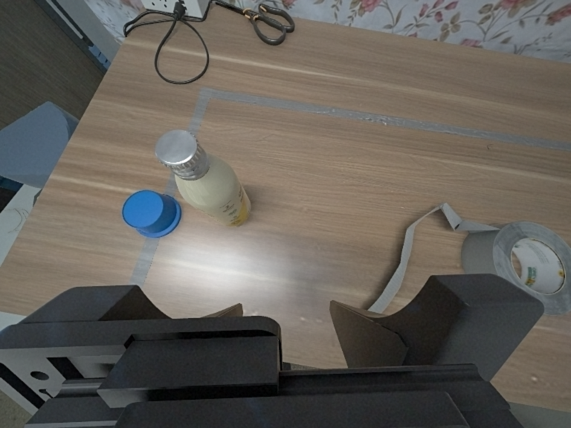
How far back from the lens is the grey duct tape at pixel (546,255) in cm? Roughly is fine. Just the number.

28

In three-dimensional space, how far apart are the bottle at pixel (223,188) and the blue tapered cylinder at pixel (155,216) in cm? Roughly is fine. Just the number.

16

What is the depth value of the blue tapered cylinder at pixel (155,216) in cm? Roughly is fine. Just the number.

27

